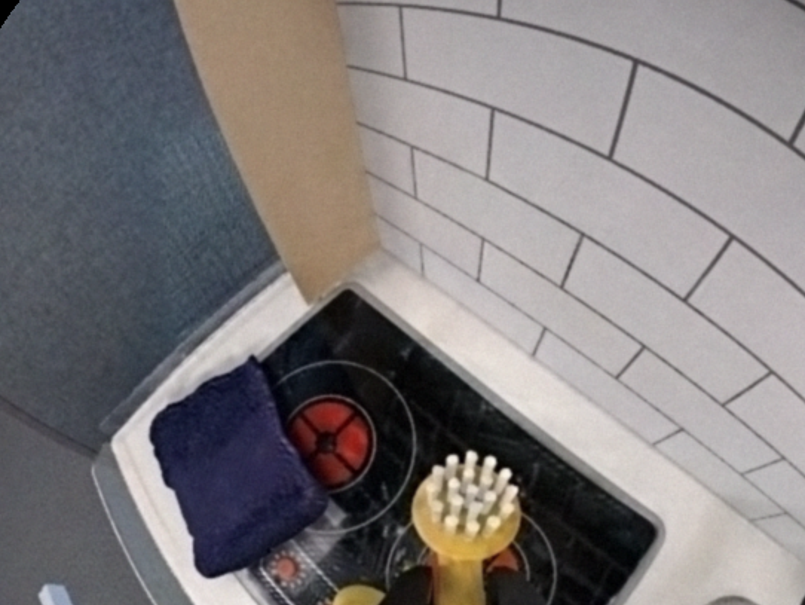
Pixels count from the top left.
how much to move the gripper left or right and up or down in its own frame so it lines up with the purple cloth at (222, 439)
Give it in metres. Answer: left: 0.141 m, then up: 0.029 m
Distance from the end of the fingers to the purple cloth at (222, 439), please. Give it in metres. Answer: 0.161 m
